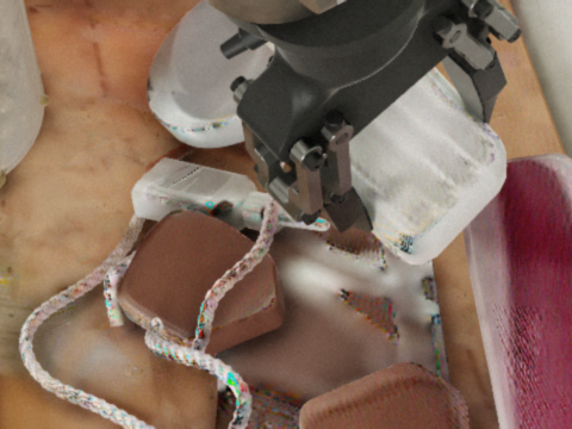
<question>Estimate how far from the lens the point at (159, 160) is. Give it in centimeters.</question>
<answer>103.1 cm</answer>
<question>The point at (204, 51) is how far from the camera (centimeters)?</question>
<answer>104.5 cm</answer>
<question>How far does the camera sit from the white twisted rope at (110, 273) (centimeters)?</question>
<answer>95.8 cm</answer>
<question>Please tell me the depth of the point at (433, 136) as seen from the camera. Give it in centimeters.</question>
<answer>83.7 cm</answer>
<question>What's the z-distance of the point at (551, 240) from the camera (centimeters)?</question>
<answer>89.5 cm</answer>
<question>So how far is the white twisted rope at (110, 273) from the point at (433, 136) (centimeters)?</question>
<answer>18.8 cm</answer>
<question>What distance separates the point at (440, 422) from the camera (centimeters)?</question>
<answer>89.3 cm</answer>
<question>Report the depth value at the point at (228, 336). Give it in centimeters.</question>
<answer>93.3 cm</answer>
